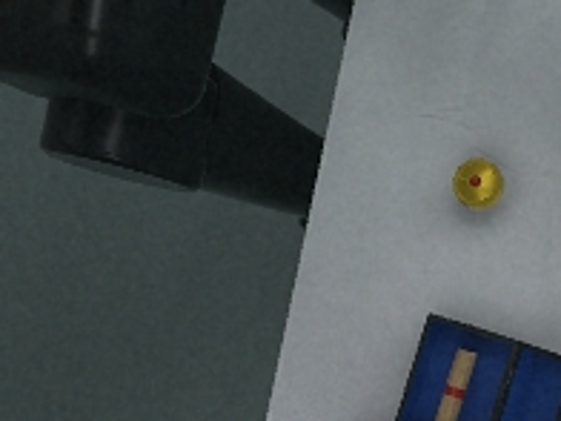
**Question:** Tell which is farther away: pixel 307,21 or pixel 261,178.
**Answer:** pixel 307,21

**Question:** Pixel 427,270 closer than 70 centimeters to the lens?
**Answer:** yes

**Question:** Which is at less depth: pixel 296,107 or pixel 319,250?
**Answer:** pixel 319,250

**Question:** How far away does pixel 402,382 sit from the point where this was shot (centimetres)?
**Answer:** about 53.8 centimeters

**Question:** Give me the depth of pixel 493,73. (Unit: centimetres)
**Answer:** about 55.0 centimeters

